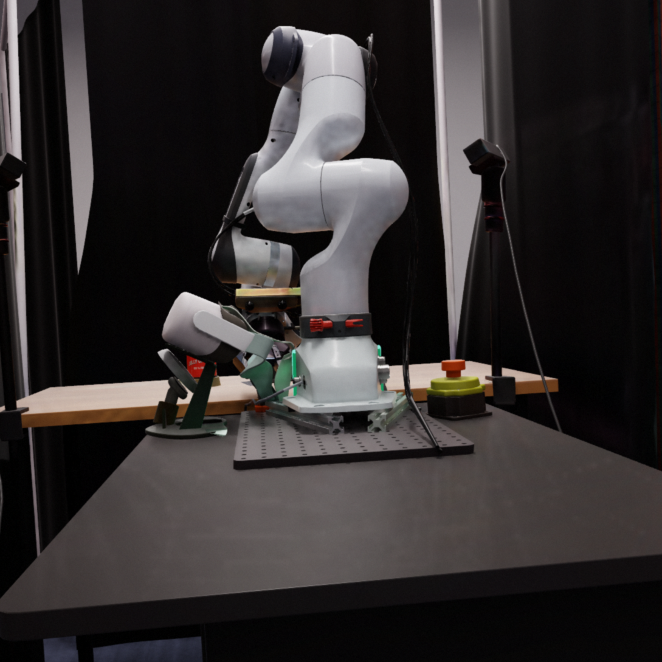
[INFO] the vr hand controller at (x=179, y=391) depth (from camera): 1.3 m
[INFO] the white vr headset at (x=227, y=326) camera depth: 1.2 m
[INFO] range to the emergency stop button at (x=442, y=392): 1.2 m
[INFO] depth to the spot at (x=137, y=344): 2.3 m
